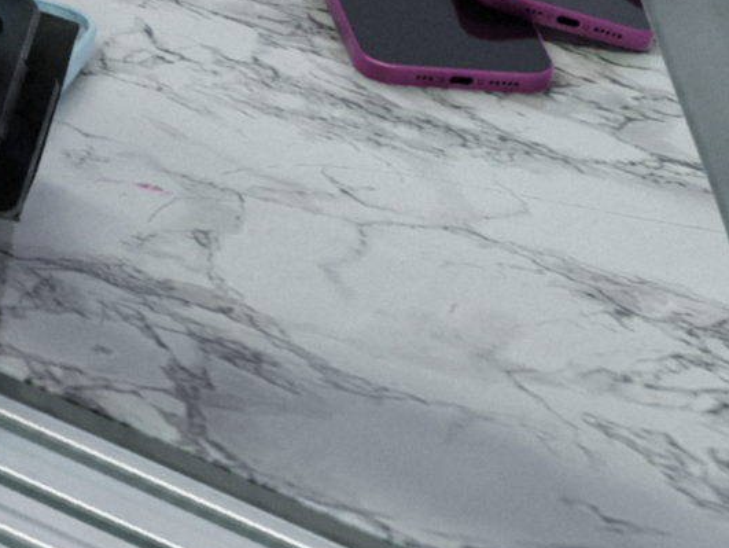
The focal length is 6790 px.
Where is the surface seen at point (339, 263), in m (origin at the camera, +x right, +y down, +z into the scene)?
(-0.008, -0.004, 2.201)

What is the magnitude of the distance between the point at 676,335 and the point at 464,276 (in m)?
0.072

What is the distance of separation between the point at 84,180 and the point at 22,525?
231 mm

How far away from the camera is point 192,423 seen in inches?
82.08

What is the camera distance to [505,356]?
2163mm

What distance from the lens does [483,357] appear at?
216.0cm

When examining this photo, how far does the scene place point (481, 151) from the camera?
2295 mm

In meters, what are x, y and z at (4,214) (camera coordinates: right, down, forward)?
(-0.112, -0.018, 2.125)

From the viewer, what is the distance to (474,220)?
2247 mm

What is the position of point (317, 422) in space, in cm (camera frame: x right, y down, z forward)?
(-1.4, 4.6, 210.0)

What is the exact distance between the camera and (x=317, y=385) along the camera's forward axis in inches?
83.56

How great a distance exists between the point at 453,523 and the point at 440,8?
35.4 centimetres

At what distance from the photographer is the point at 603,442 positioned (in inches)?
83.56

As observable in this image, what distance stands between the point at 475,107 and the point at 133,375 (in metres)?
0.261

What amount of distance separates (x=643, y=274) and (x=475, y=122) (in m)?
0.110

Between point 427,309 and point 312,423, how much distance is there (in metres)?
0.098

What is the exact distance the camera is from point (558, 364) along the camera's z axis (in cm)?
216.5

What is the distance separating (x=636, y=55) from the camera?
2389mm
